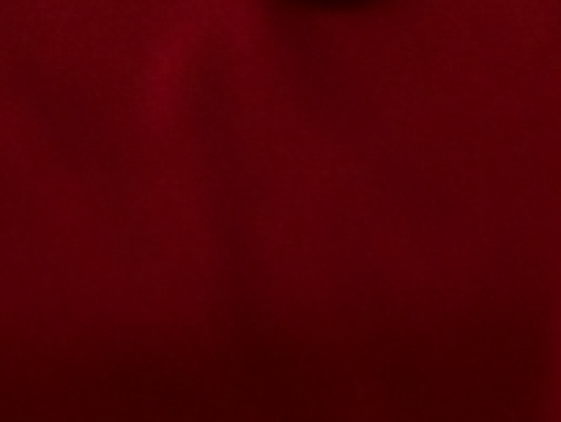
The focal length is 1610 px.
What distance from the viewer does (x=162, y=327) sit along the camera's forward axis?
399 millimetres

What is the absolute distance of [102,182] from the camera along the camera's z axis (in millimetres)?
420

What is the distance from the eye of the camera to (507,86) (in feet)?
1.429

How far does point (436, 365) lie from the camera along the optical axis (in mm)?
394

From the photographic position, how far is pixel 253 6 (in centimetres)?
44.8

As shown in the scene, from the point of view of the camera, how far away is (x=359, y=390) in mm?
391

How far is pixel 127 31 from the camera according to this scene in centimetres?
44.5

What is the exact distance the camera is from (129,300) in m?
0.402
